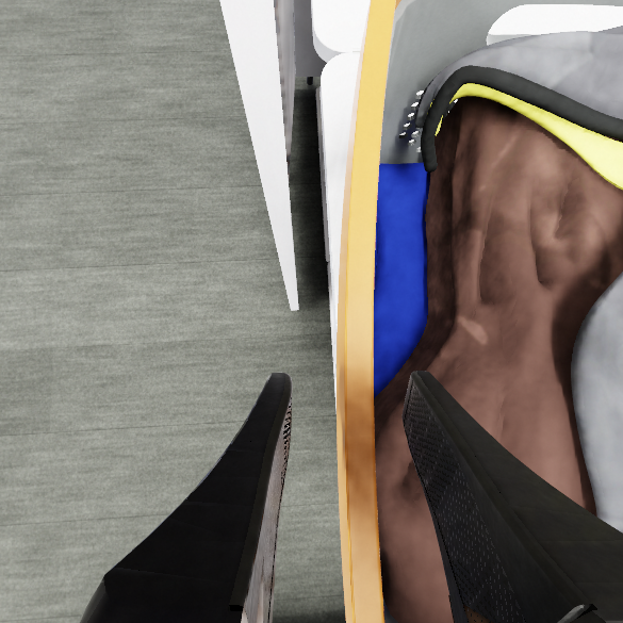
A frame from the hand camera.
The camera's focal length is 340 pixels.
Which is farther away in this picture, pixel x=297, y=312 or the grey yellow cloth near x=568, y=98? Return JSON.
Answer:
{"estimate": "pixel x=297, y=312"}
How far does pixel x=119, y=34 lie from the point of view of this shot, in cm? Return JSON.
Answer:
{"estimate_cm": 120.5}
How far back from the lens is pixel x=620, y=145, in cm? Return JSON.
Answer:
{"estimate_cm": 20.5}
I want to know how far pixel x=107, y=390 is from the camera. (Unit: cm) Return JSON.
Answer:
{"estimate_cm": 101.8}
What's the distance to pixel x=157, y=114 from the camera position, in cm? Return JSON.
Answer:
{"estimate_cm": 116.1}
